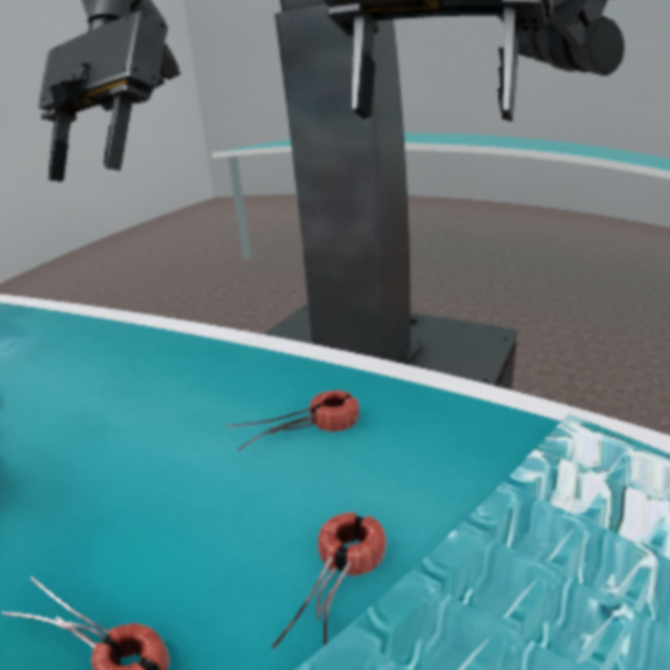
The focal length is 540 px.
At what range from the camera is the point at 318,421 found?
29.1 centimetres

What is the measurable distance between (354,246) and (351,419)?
620mm

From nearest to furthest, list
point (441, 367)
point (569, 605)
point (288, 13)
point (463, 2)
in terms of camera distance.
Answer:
point (569, 605)
point (463, 2)
point (288, 13)
point (441, 367)

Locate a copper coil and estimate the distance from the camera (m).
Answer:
[329,416], 0.286 m

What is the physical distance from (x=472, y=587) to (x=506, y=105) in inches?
11.40

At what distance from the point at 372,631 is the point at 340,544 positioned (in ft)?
0.146

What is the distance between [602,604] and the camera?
0.158m

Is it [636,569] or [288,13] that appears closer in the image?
[636,569]

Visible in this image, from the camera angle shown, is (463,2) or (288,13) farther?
(288,13)

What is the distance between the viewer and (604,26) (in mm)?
532

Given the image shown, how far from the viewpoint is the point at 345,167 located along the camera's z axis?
2.727 ft

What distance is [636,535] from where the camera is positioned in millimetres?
201

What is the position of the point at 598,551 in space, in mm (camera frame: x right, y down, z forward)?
(109, 81, 188)

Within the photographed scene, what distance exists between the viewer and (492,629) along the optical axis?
0.154m

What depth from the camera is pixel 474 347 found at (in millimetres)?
1074

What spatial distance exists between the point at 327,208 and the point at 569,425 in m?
0.674

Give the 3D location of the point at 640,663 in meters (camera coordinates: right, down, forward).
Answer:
(0.112, 0.105, 0.143)

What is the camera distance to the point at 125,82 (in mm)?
500
